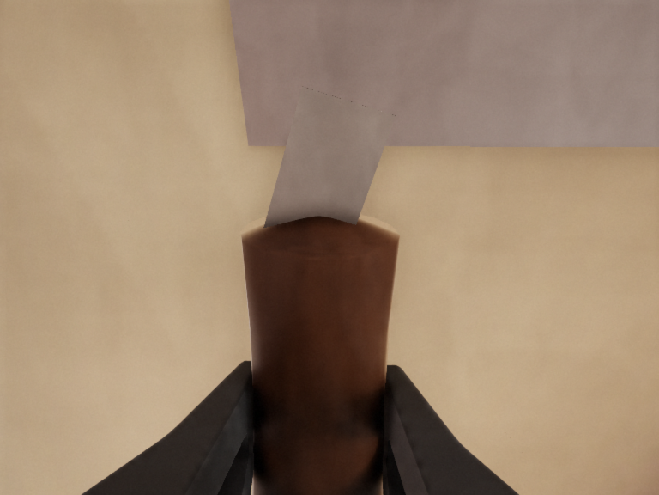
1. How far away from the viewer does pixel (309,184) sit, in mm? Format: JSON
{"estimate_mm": 85}
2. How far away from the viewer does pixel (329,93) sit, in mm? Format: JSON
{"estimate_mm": 79}
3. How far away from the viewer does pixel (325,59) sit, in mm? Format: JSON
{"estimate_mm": 76}
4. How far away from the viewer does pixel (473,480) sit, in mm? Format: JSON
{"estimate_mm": 70}
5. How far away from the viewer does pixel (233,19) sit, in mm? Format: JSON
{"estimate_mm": 74}
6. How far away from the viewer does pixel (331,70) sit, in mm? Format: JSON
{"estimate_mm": 77}
